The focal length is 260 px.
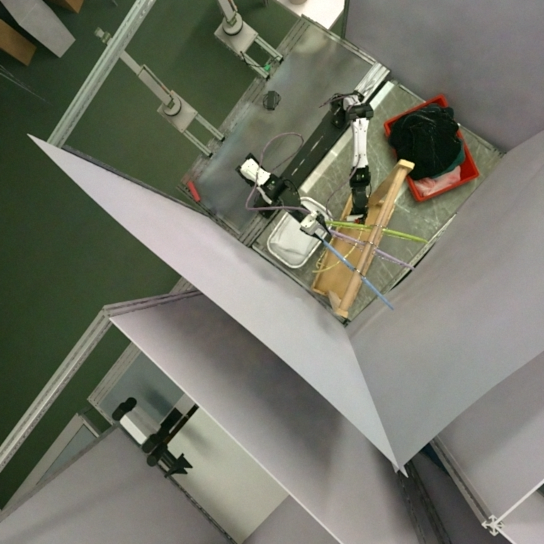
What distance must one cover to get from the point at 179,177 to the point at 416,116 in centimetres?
209.9

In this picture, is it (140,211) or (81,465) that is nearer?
(140,211)

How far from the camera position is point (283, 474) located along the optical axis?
608 mm

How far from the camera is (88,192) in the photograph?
1.862 ft

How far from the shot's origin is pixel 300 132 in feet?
4.801

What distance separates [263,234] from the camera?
1.511 meters

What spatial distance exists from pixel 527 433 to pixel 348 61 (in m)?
1.705

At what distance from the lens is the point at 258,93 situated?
4.948ft

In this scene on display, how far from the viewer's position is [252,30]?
1437 mm

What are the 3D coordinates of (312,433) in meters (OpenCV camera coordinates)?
(0.127, 0.512, 0.838)

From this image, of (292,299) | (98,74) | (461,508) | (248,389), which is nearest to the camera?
(98,74)

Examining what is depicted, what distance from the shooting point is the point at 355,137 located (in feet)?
3.459

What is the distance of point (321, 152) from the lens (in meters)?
1.444

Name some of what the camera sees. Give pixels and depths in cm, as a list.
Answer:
- pink cloth (448, 178): 127.0 cm
- white basket (305, 260): 138.6 cm
- black garment (426, 130): 117.9 cm
- green hanger (409, 236): 94.0 cm
- blue hanger (377, 292): 96.2 cm
- red plastic basket (471, 169): 126.6 cm

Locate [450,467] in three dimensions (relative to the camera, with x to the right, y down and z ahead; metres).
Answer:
(0.447, 0.488, 0.659)

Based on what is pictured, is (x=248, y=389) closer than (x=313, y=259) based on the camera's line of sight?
Yes

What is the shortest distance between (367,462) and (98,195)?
115.7cm

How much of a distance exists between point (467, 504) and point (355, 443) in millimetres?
829
